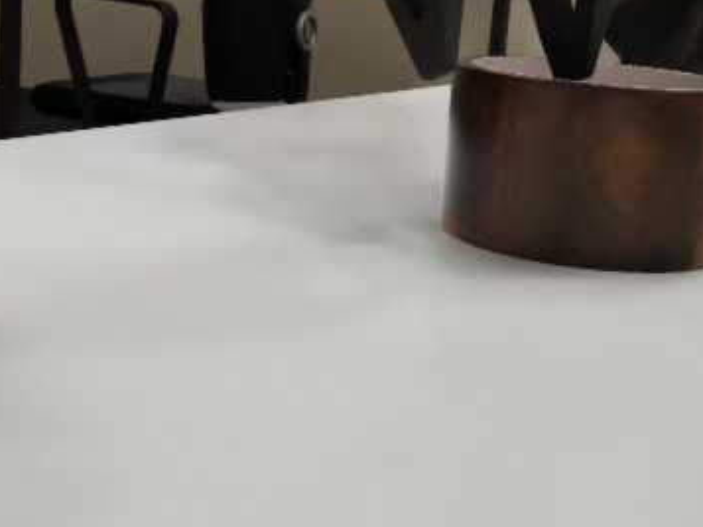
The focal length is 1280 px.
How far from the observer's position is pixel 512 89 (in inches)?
13.37

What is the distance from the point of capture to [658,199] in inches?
13.25

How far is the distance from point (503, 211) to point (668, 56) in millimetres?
227

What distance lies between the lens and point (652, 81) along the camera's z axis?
1.306ft

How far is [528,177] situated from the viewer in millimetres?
341

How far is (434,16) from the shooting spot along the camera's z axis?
1.065 ft

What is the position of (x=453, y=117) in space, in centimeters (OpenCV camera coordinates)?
(2.9, -4.2, 36.5)

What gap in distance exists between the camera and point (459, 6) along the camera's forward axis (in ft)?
1.057

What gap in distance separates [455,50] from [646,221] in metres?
0.068

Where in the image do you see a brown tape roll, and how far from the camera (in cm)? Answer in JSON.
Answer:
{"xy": [640, 201], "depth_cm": 33.6}

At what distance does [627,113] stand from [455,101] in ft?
0.177

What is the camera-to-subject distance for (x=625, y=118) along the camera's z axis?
330 mm

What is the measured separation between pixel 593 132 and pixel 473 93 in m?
0.038

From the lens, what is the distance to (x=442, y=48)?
325 millimetres

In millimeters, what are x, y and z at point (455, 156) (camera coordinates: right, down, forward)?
(30, -30, 363)
